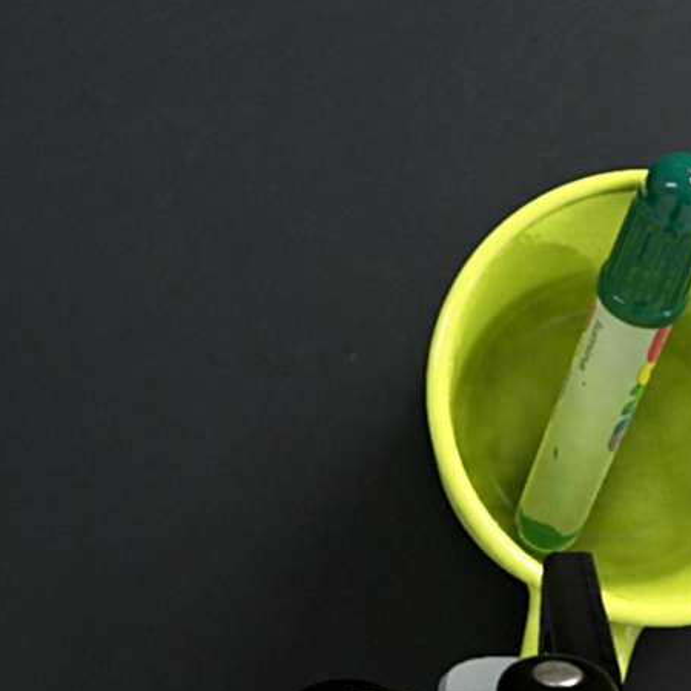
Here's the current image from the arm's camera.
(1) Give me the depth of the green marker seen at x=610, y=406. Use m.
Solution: Seen from the camera, the green marker seen at x=610, y=406 lies at a depth of 0.260m.
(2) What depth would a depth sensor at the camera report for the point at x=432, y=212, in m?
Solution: The estimated depth of the point at x=432, y=212 from the camera is 0.338m.
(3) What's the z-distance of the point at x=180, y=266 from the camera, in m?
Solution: The distance between the lens and the point at x=180, y=266 is 0.341m.
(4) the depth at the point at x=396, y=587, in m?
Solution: The estimated depth of the point at x=396, y=587 from the camera is 0.323m.
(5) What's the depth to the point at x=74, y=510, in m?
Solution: The point at x=74, y=510 has a depth from the camera of 0.333m.
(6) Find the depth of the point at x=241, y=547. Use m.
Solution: Along the camera's viewing axis, the point at x=241, y=547 is 0.328m out.
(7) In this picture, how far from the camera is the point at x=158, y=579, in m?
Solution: In this image, the depth of the point at x=158, y=579 is roughly 0.329m.
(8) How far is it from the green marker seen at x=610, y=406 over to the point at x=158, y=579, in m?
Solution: The 3D distance between the green marker seen at x=610, y=406 and the point at x=158, y=579 comes to 0.133m.
